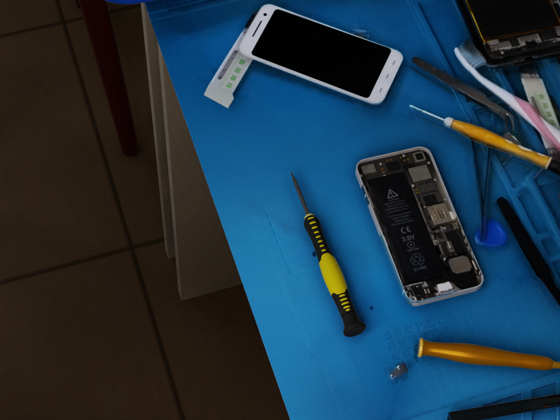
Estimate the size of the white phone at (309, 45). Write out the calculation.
True span ≈ 12.4 cm
Edge pixels: (251, 23), (394, 77)
Span in the image = √((394 - 251)² + (77 - 23)²) = 153 px
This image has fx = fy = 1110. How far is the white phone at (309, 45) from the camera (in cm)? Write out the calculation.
Distance from the camera = focal length · true span / span in the image = 1110 · 12.4 / 153 = 90.0 cm
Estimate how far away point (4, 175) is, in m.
1.71
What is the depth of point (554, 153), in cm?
85.2
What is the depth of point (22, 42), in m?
1.84
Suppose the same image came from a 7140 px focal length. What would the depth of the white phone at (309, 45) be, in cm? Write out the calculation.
Distance from the camera = focal length · true span / span in the image = 7140 · 12.4 / 153 = 578.7 cm
